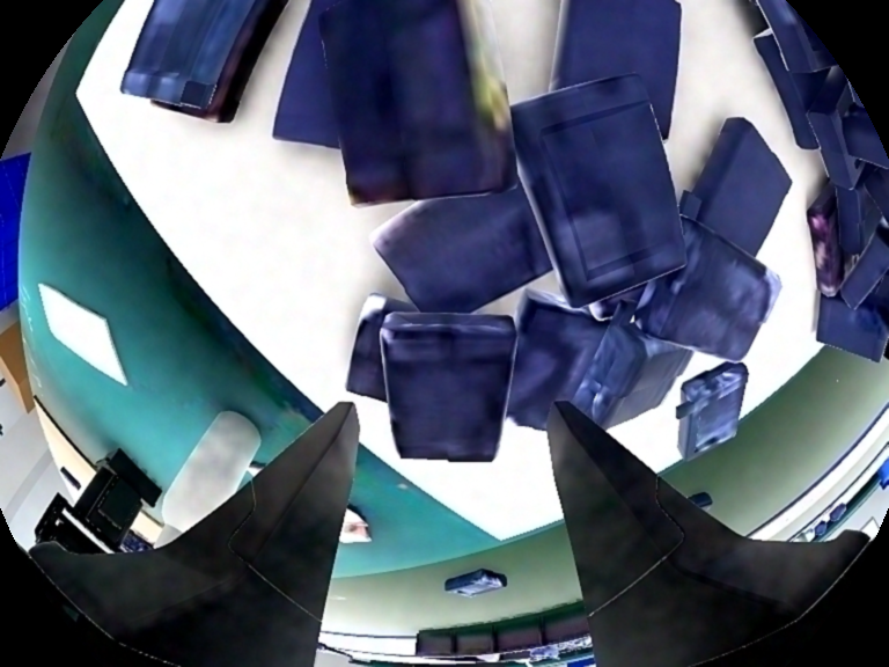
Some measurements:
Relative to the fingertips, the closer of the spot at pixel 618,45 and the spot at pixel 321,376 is the spot at pixel 321,376.
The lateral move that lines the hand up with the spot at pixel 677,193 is 72 millimeters right.
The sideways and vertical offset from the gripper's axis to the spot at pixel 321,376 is 50 millimeters left and 12 millimeters down.
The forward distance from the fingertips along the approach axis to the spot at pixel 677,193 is 28 millimeters.
